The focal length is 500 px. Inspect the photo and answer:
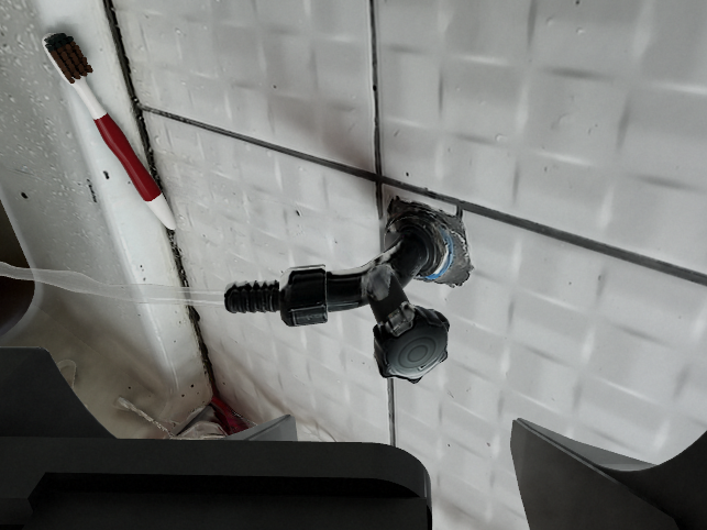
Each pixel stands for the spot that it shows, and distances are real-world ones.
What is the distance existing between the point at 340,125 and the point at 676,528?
0.731ft

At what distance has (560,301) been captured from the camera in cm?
23.2

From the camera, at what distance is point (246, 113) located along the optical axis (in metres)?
0.30

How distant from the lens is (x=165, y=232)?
0.44m

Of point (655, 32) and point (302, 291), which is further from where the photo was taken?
point (302, 291)

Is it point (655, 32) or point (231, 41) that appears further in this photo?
point (231, 41)

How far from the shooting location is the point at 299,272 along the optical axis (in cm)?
22.3

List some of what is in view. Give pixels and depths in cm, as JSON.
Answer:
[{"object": "black tap fixture", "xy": [404, 359], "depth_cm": 19.8}, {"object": "black wall tap", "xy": [413, 251], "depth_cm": 24.1}]

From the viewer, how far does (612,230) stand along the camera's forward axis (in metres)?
0.20

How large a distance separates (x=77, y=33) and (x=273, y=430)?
310 mm

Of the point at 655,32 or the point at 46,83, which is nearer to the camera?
the point at 655,32

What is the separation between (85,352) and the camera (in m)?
0.55

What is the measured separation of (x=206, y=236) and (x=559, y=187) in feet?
0.97

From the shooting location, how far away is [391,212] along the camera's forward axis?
0.27m

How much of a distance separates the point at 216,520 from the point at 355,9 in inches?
8.57

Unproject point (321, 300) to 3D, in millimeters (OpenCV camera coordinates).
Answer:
(-12, 11, 220)

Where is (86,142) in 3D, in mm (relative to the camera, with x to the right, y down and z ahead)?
(-185, -91, 358)

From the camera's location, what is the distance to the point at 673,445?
0.779ft
